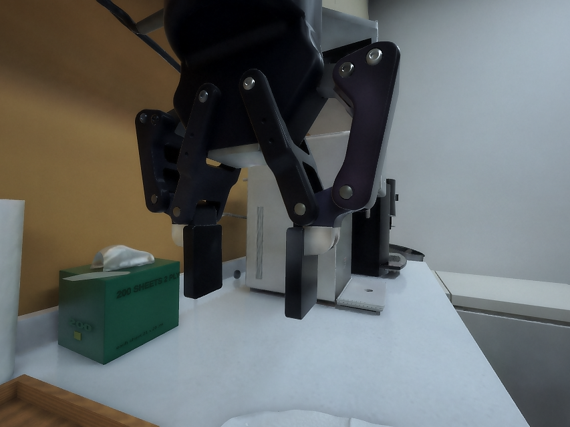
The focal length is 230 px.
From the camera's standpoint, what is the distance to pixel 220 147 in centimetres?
10.7

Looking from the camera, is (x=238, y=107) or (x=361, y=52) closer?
(x=361, y=52)

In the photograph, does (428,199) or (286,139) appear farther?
(428,199)

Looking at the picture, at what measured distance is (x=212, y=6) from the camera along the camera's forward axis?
0.089 metres

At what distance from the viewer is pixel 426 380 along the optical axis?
0.891 ft

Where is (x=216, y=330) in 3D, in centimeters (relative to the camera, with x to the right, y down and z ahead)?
(-11.6, 20.3, 40.1)

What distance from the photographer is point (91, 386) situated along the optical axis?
27.7 centimetres

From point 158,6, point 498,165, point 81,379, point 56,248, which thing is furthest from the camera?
point 498,165

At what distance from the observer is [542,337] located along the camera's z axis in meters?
0.805

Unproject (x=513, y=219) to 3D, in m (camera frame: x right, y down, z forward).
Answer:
(1.285, 0.032, 1.188)

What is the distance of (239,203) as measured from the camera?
2.606ft

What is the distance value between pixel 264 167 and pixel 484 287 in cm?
119.6

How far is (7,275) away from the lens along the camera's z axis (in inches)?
11.21

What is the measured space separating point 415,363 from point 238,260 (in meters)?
0.575

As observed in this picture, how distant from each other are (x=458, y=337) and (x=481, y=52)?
1704 millimetres

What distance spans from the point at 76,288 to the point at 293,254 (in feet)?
1.319

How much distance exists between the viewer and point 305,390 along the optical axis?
0.262m
